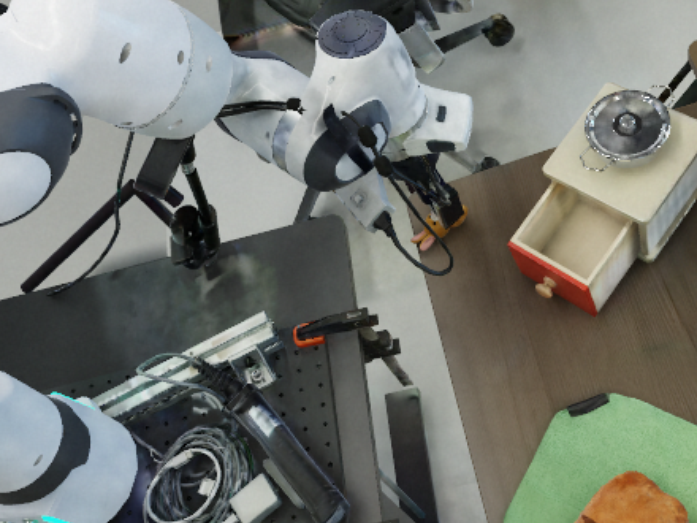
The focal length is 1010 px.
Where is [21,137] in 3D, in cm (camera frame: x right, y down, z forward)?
(-21.3, -8.2, 67.6)

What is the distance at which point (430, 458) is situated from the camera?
1911 mm

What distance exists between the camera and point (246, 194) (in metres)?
2.375

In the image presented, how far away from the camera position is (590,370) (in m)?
1.191

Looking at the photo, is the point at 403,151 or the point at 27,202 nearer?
the point at 27,202

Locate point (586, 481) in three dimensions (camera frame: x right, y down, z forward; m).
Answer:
(0.271, 0.249, 1.131)

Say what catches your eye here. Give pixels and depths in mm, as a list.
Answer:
- silver round cookware [618, 135]: 1160 mm
- wooden box [586, 235]: 1259 mm
- white charger [247, 509]: 1172 mm

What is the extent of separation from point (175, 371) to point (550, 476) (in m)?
0.477

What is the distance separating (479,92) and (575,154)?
1143 millimetres

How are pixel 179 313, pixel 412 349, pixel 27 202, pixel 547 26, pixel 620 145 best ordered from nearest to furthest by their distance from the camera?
pixel 27 202 → pixel 620 145 → pixel 179 313 → pixel 412 349 → pixel 547 26

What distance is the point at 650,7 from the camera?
2286mm

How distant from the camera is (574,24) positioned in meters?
2.327

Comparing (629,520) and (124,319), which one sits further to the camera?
(124,319)

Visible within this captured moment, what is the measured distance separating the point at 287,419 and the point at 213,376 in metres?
0.103

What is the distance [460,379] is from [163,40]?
62.7cm

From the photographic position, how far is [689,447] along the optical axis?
1.113 m

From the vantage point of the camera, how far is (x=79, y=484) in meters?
1.133

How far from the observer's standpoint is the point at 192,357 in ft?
4.145
